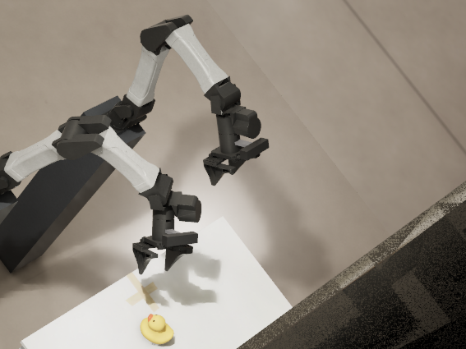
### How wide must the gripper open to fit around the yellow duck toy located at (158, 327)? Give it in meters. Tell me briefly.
About 0.07 metres across.

